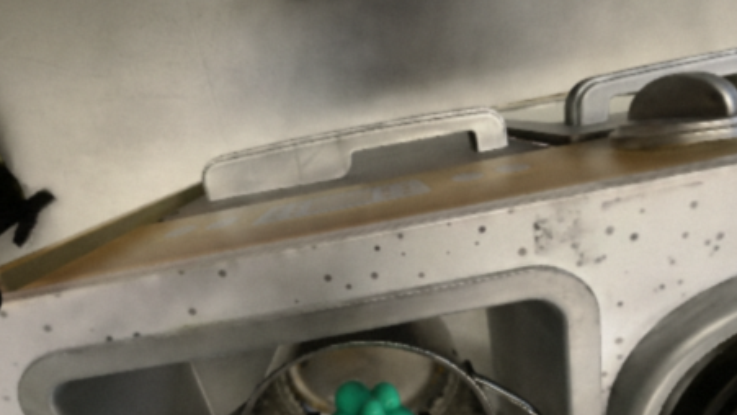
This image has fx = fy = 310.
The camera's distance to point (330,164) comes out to 24.5 centimetres.
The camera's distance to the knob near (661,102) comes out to 16.0 centimetres.
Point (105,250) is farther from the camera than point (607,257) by 5.7 centimetres.
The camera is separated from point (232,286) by 13.0 centimetres.
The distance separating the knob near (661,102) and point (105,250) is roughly 31.5 centimetres.
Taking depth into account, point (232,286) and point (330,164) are 13.5 centimetres apart.
